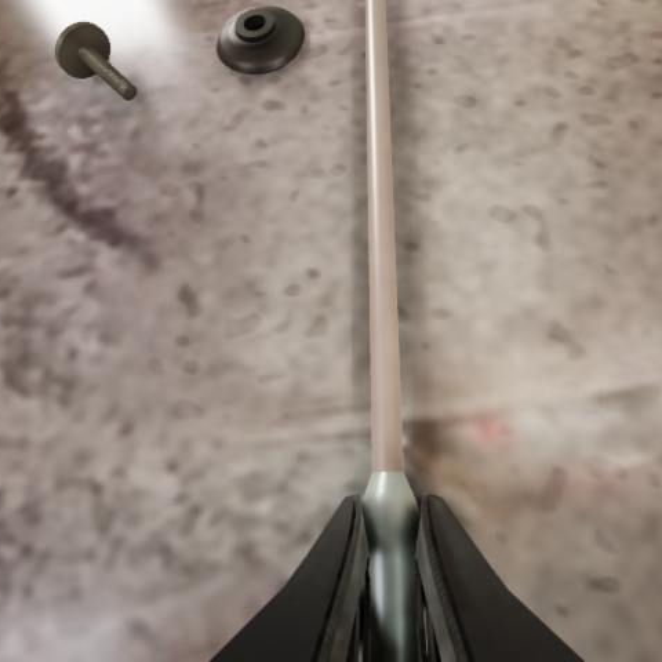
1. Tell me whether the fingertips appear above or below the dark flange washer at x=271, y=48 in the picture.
In the picture, the fingertips are below the dark flange washer at x=271, y=48.
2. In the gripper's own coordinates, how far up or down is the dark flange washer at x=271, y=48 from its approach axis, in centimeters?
In the gripper's own frame, the vertical correction needed to align with the dark flange washer at x=271, y=48 is 10.7 cm up.
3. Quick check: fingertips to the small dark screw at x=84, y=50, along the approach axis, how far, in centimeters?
The remaining forward travel before the fingers are even with the small dark screw at x=84, y=50 is 10.0 cm.
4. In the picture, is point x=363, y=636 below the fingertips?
Yes.
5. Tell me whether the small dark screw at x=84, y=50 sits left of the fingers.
yes
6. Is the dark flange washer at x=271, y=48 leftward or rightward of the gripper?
The lateral correction needed for the dark flange washer at x=271, y=48 is to the left.
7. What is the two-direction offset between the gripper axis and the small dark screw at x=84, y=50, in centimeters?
To center the small dark screw at x=84, y=50 on the tool axis, the gripper moves 10.2 cm left and 10.6 cm up.
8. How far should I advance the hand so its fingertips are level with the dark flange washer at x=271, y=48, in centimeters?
The fingertips would draw level with the dark flange washer at x=271, y=48 after a forward move of 10.3 cm.
